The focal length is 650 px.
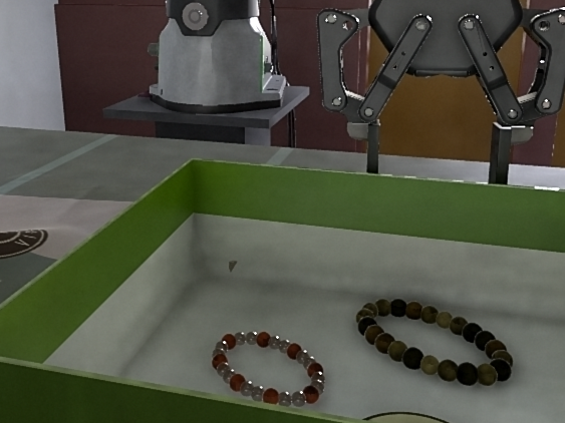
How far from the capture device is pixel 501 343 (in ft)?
1.049

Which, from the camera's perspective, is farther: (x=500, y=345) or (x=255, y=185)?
(x=255, y=185)

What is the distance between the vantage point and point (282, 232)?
37.7cm

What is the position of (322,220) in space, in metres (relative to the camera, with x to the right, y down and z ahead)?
(0.023, 0.004, 0.369)

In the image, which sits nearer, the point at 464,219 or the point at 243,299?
the point at 464,219

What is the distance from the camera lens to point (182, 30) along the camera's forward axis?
31.28 inches

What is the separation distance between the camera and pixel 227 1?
777mm

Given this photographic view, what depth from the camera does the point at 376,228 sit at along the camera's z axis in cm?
36.3

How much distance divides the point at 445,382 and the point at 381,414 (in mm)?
45

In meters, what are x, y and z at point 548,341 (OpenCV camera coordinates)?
(0.134, 0.065, 0.336)

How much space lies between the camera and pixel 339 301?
0.371 m

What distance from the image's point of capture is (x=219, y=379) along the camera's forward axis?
0.303 metres

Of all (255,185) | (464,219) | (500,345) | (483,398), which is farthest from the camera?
(255,185)

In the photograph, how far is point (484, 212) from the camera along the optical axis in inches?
13.63

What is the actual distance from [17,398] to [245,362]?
0.452ft

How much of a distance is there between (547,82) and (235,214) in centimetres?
19.0

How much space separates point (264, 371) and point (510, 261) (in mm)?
145
